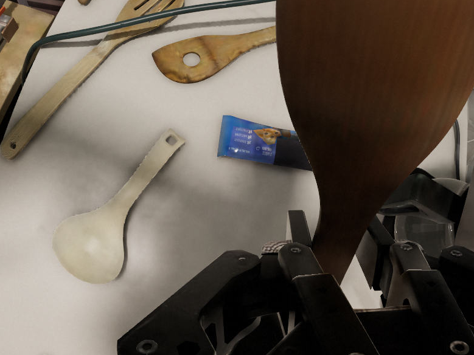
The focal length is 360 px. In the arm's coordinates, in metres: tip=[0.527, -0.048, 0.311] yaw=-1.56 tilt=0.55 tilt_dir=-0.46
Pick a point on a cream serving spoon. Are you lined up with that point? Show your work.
Cream serving spoon: at (86, 240)
Spot straight below the gripper: (232, 233)
Gap right in the picture: about -0.162 m
Gap up in the picture: about -0.013 m
Picture right, in the arm's axes = (cos(yaw), sin(yaw)) = (cos(-1.56), sin(-1.56)) = (0.011, -1.000)
Picture up, in the arm's axes = (-sin(yaw), cos(yaw)) = (1.000, 0.011)
Move = gap right * picture right + gap up * picture up = -0.162 * (0.011, -1.000) + (-0.013) * (1.000, 0.011) = (-0.015, 0.162) m
Goal = tip + move = (0.527, -0.048) + (-0.015, 0.162) = (0.512, 0.114) m
Distance to move = sqrt((-0.015)^2 + 0.162^2) = 0.163 m
Lined up (within 0.02 m)? 0.163 >= 0.02, so no
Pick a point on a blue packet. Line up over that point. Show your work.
Blue packet: at (271, 147)
Spot straight below the gripper: (232, 233)
Gap right in the picture: about 0.040 m
Gap up in the picture: about 0.100 m
Picture right, in the arm's axes = (cos(yaw), sin(yaw)) = (cos(-1.56), sin(-1.56)) = (0.011, -1.000)
Picture up, in the arm's axes = (-sin(yaw), cos(yaw)) = (1.000, 0.011)
Move = gap right * picture right + gap up * picture up = 0.040 * (0.011, -1.000) + 0.100 * (1.000, 0.011) = (0.100, -0.039) m
Goal = tip + move = (0.527, -0.048) + (0.100, -0.039) = (0.627, -0.087) m
Distance to move = sqrt(0.100^2 + (-0.039)^2) = 0.107 m
Lined up before moving (within 0.02 m)? 0.107 >= 0.02, so no
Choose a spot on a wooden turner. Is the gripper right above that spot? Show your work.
Wooden turner: at (210, 57)
Spot straight below the gripper: (232, 233)
Gap right in the picture: about -0.036 m
Gap up in the picture: about 0.207 m
Picture right, in the arm's axes = (cos(yaw), sin(yaw)) = (cos(-1.56), sin(-1.56)) = (0.011, -1.000)
Picture up, in the arm's axes = (-sin(yaw), cos(yaw)) = (1.000, 0.011)
Move = gap right * picture right + gap up * picture up = -0.036 * (0.011, -1.000) + 0.207 * (1.000, 0.011) = (0.207, 0.038) m
Goal = tip + move = (0.527, -0.048) + (0.207, 0.038) = (0.734, -0.010) m
Distance to move = sqrt(0.207^2 + 0.038^2) = 0.210 m
Lined up (within 0.02 m)? 0.210 >= 0.02, so no
